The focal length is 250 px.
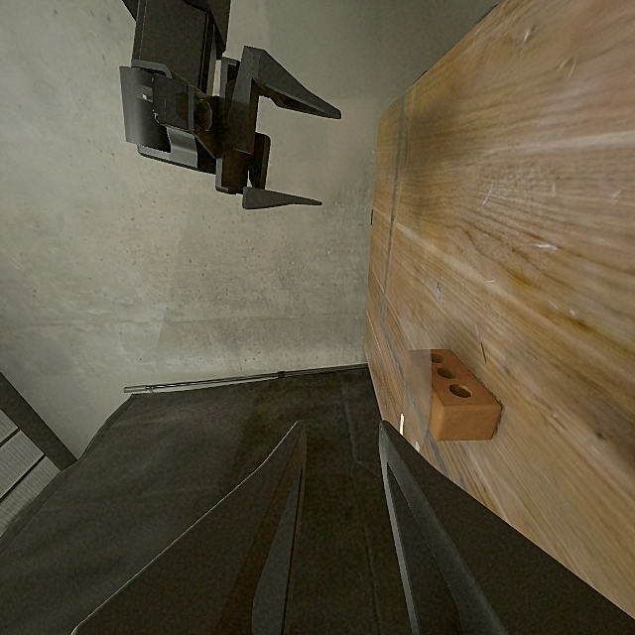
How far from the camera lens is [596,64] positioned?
0.139 meters

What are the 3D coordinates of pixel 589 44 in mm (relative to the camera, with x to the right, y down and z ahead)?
(154, -154, 142)

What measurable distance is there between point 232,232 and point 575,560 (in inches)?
34.31

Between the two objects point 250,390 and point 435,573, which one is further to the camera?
point 250,390

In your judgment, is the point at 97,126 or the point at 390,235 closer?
the point at 390,235

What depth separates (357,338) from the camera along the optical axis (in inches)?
38.71

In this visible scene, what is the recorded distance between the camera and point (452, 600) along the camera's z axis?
0.215 feet

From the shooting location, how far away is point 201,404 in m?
0.868

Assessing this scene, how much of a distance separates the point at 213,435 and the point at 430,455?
0.602 metres

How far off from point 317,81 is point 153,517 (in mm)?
1076

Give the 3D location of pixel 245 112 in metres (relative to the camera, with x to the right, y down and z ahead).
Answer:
(-0.062, -0.177, 0.216)

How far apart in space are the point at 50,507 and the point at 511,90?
3.568 ft

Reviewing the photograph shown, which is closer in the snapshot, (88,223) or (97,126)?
(97,126)

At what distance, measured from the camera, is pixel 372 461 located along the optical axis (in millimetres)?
636

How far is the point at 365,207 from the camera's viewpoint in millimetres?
749

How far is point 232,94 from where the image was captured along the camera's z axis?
214 millimetres

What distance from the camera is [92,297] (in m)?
0.904

